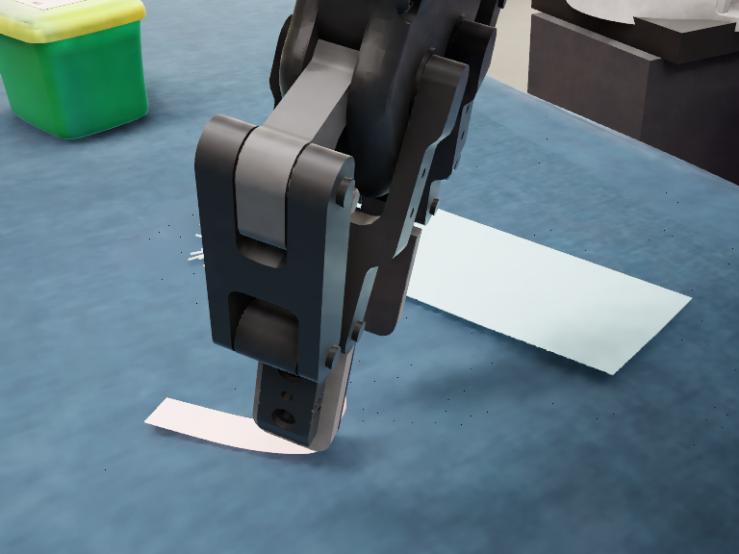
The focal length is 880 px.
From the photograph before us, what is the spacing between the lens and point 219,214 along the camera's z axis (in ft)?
0.500

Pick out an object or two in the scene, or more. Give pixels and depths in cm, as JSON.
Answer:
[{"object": "pale rectangular tag", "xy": [624, 321], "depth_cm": 31.9}, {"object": "small pink strip", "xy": [199, 426], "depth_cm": 27.9}]

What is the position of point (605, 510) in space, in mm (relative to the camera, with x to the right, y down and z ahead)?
(66, 65, 244)

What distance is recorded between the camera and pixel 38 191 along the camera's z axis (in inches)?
17.35

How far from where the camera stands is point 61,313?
1.126 ft

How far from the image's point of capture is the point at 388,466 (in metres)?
0.262

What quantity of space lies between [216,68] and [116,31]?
0.121 metres

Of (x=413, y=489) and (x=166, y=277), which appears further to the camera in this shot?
(x=166, y=277)

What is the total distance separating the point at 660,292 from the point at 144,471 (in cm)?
20.0

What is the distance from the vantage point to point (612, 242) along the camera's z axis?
0.372 m

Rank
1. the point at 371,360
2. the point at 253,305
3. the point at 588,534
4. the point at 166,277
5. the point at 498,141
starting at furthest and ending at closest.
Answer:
the point at 498,141
the point at 166,277
the point at 371,360
the point at 588,534
the point at 253,305

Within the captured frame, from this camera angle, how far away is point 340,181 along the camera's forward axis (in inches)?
5.63

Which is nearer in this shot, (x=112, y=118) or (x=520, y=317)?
(x=520, y=317)

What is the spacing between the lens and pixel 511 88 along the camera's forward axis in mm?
541

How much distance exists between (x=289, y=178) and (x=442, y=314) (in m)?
0.196

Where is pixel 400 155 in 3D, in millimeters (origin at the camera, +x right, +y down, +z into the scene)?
(6, -25, 182)

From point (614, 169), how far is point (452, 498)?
0.238 metres

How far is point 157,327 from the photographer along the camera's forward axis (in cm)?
33.2
